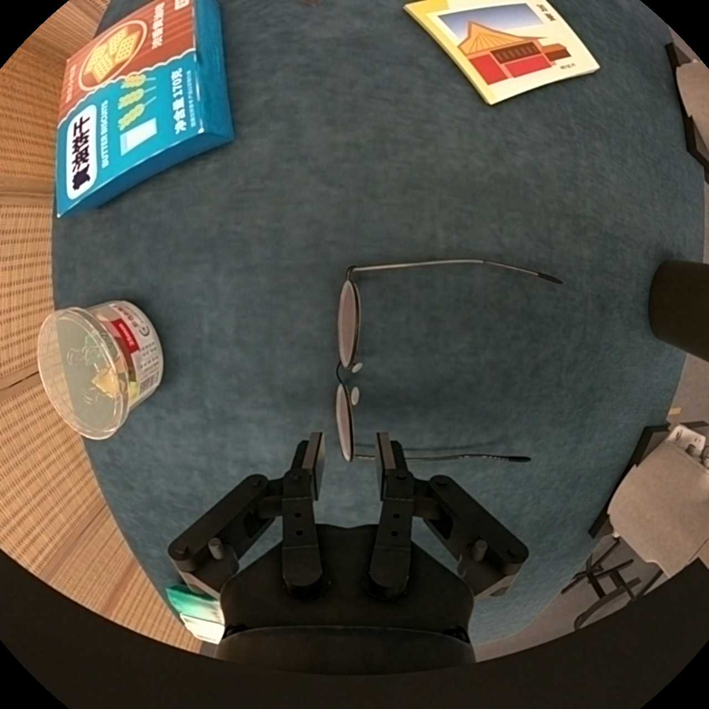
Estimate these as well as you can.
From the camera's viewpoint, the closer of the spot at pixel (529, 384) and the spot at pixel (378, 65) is the spot at pixel (378, 65).
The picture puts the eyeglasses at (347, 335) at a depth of 17.8cm.
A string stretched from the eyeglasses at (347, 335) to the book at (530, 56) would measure 26.7cm.
